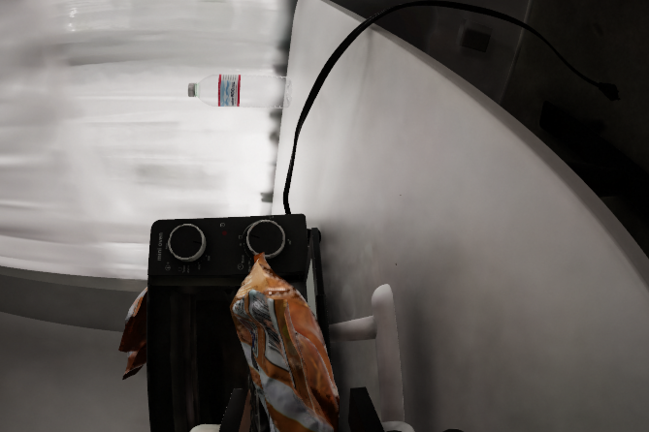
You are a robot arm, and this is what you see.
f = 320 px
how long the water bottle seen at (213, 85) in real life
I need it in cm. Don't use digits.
Eighteen centimetres.
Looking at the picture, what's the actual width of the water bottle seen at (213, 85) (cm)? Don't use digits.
Six centimetres.
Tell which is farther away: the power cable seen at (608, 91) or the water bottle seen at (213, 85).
The water bottle.
